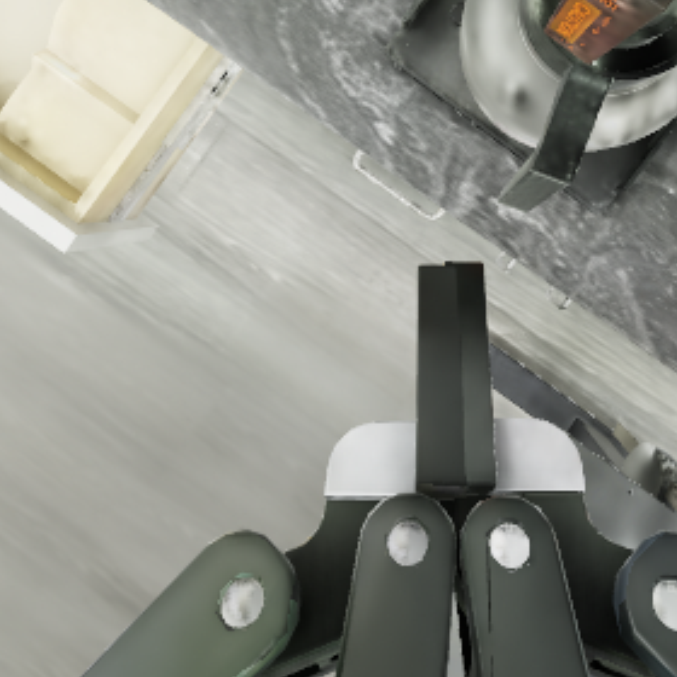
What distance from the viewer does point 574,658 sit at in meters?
0.075

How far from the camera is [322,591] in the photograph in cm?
8.8

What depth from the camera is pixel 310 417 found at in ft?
4.784

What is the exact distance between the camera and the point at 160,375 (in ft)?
4.873

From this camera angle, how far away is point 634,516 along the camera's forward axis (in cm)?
64.2

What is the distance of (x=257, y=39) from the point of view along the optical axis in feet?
1.541

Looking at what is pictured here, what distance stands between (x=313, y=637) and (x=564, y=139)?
27.9 cm

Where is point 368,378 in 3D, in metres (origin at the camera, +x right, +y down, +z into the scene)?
(0.077, 0.063, 1.421)

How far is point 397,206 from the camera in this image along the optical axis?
1.326 meters

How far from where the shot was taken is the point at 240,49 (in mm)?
474

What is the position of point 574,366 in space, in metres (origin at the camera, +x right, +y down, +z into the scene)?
(0.514, 0.048, 1.350)

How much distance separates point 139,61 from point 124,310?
3.114 feet

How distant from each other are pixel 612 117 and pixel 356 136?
0.686 ft

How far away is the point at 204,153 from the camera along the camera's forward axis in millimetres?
1361

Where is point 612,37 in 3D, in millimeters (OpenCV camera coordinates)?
(89, -96, 174)
